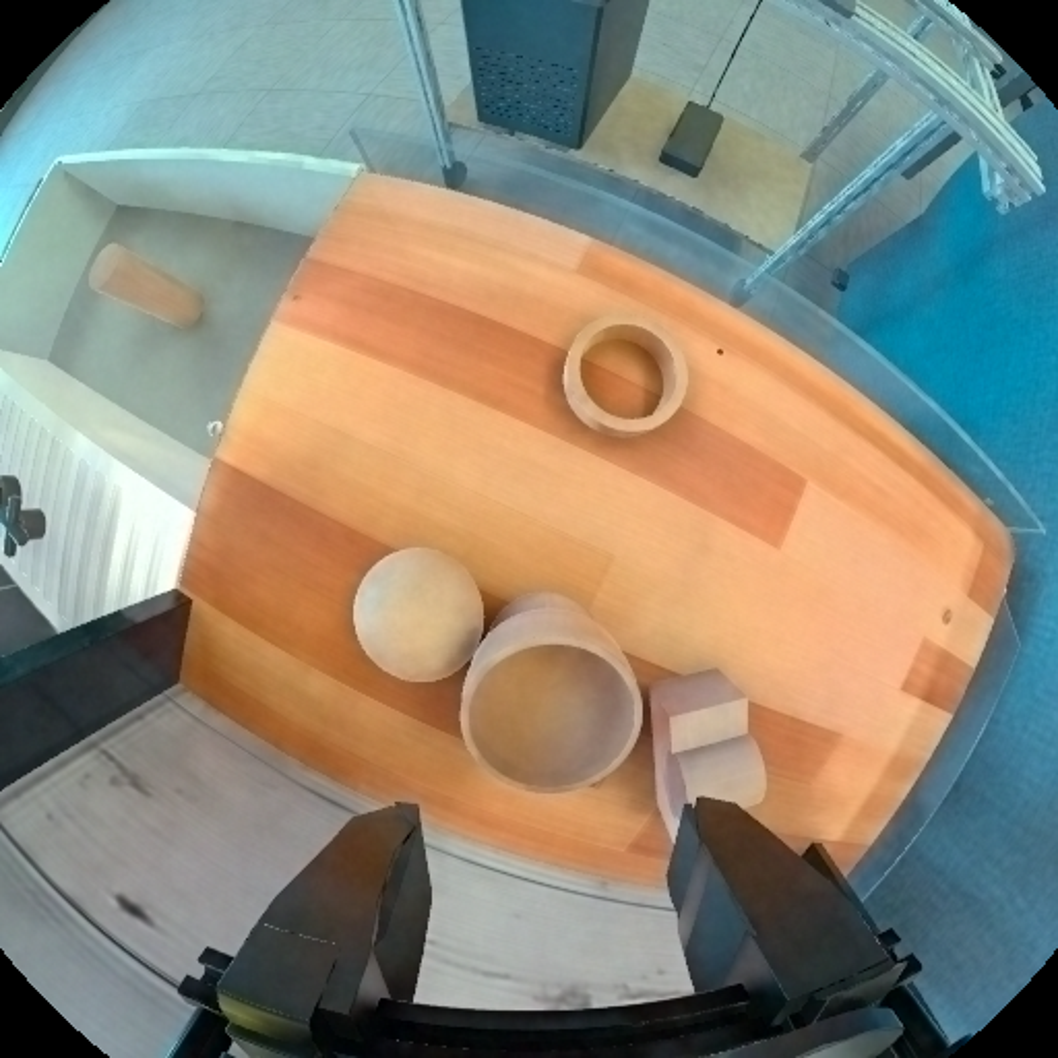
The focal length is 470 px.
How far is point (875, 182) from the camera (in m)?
0.277
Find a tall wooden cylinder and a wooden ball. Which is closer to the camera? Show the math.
Tall wooden cylinder: pixel (141, 275), depth ≈ 17.6 cm
Wooden ball: pixel (399, 598), depth ≈ 12.2 cm
Depths: 12.2 < 17.6
Closer: wooden ball
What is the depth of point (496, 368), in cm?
15.8
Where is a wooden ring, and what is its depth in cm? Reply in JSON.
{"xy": [631, 329], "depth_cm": 14.5}
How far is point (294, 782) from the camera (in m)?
0.157
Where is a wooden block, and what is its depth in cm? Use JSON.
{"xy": [711, 709], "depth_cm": 13.7}
